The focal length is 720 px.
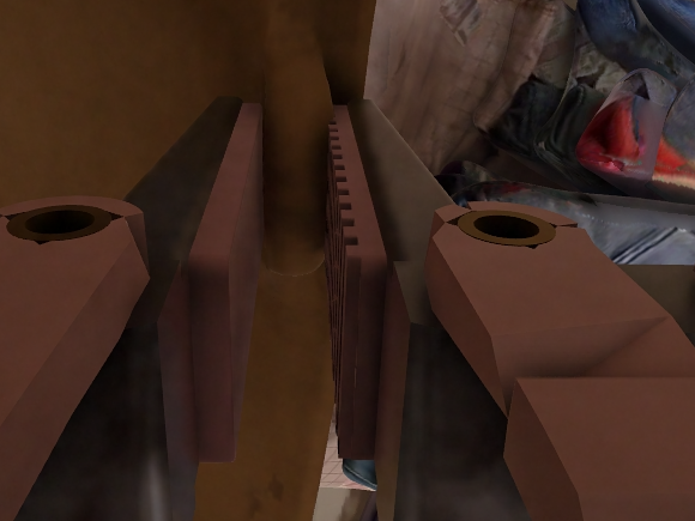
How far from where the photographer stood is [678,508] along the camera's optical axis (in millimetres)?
23

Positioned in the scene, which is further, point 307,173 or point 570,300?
point 307,173

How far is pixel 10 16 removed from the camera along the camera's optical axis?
196 mm

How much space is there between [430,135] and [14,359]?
572mm

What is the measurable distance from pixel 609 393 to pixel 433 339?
15mm

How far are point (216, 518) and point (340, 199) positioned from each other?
0.135 meters

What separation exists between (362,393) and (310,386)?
0.291ft

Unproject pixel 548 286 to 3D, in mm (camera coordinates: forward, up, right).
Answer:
(37, -1, 10)

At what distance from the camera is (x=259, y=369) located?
0.509 ft

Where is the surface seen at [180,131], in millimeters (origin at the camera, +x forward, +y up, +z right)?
(152, 27, -35)

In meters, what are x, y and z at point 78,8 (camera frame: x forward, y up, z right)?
(0.171, 0.060, -0.064)

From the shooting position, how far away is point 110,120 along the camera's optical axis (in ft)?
0.573

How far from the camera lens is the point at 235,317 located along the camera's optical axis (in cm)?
6.0

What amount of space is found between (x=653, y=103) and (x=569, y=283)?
19.24 inches

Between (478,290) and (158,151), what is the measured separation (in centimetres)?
13.6

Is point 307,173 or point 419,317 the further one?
point 307,173

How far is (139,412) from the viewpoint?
0.043 metres

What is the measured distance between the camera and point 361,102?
0.103m

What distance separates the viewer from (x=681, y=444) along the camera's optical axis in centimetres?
2.6

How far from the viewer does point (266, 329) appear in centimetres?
14.8
